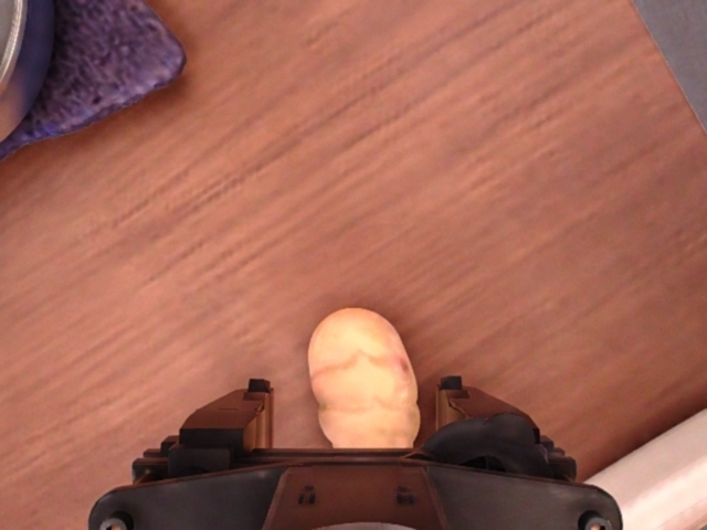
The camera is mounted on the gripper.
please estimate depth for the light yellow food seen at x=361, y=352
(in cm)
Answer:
16.1cm.
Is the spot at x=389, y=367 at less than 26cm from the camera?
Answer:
Yes.
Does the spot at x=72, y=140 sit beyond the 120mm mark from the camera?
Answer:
Yes.
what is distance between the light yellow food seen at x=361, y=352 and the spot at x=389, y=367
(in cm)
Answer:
0.9cm.
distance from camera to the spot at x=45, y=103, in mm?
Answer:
151mm.
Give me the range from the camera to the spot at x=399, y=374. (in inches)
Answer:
6.5in.
